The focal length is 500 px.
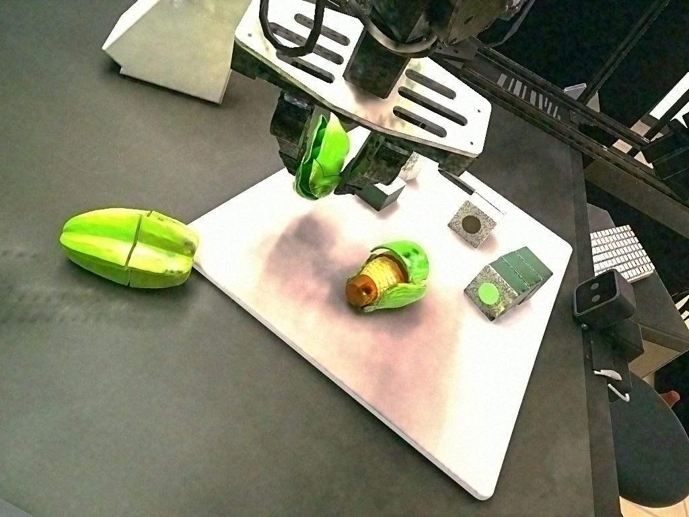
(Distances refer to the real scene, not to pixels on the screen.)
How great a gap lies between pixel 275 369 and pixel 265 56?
185 mm

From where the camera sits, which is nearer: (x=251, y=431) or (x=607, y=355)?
(x=251, y=431)

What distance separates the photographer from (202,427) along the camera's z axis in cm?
27.4

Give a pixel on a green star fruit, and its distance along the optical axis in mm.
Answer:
(179, 243), 300 mm

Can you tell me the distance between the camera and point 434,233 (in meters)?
0.475

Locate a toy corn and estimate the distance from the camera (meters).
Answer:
(410, 254), 0.361 meters

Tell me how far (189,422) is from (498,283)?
0.258 metres

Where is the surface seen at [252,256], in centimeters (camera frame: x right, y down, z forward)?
(-6.7, -0.2, 36.4)

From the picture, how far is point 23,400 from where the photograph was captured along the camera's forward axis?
0.248m

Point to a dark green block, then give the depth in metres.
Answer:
(497, 280), 0.405 metres

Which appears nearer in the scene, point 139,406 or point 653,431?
point 139,406

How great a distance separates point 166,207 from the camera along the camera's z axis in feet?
1.220

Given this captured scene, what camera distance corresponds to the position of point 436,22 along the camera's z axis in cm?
22.1

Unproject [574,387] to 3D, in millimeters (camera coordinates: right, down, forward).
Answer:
(194, 108, 418)

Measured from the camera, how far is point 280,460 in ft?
0.916

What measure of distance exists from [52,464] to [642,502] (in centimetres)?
88.2

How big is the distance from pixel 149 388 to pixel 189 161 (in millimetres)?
209

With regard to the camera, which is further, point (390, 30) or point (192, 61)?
point (192, 61)

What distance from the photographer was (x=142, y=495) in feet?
0.791

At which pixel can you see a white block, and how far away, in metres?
[466,219], 0.476 metres

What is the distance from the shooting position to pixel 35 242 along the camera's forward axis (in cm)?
31.0
